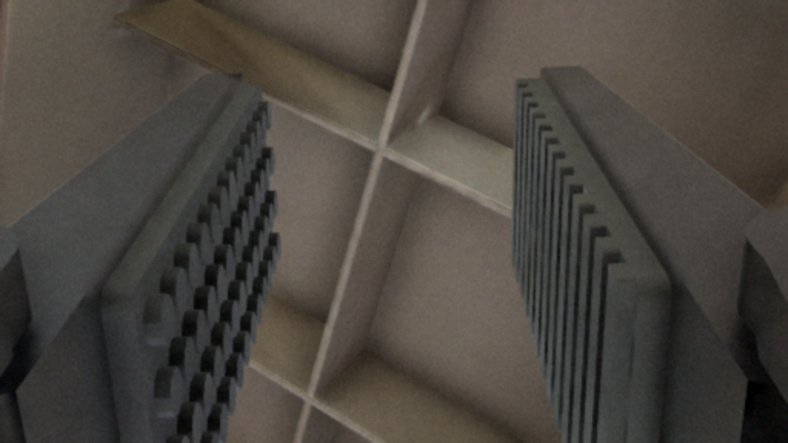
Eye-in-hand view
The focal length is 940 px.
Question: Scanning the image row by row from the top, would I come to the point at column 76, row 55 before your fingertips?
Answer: yep

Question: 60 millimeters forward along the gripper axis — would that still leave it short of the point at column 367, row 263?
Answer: yep

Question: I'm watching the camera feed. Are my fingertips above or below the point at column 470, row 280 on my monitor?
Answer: above

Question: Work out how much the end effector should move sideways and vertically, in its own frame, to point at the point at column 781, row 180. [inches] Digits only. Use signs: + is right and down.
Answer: +3.2, +1.2

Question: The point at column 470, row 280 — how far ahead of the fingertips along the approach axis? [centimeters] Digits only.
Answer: 12.4

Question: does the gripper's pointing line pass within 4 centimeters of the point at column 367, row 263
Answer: nope

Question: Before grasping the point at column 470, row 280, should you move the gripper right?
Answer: yep

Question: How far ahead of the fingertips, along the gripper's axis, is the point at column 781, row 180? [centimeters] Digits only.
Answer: 9.1

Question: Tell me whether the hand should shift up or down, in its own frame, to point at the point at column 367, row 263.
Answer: down

